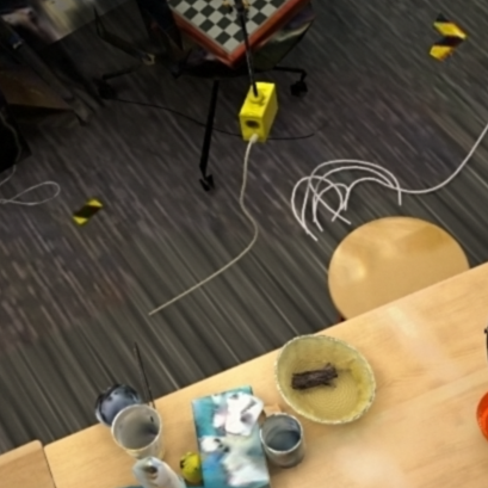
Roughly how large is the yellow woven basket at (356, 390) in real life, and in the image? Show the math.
Real size: about 20.1 cm
Opposite edges: (276, 355), (372, 403)
Size in pixels = sqrt((372 - 276)^2 + (403 - 355)^2) = 107 px
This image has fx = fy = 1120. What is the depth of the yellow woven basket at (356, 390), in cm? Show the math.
Depth = focal length * real size / size in pixels = 1120 * 20.1 / 107 = 210.4 cm
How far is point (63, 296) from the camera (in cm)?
352.8
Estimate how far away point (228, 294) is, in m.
3.435
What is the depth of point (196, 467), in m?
2.085
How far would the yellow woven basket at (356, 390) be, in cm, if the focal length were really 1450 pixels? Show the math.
Depth = focal length * real size / size in pixels = 1450 * 20.1 / 107 = 272.4 cm
